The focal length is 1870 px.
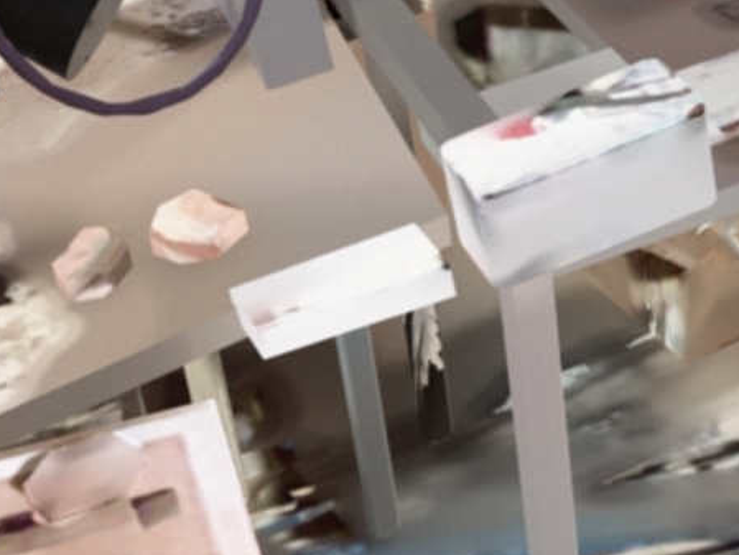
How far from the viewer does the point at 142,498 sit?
799 millimetres

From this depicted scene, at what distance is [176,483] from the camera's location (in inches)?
31.64

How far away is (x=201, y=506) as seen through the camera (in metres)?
0.79

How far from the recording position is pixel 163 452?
822 mm

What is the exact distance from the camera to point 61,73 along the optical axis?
0.72 meters

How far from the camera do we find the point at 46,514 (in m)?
0.80

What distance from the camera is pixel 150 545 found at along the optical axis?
2.537 feet
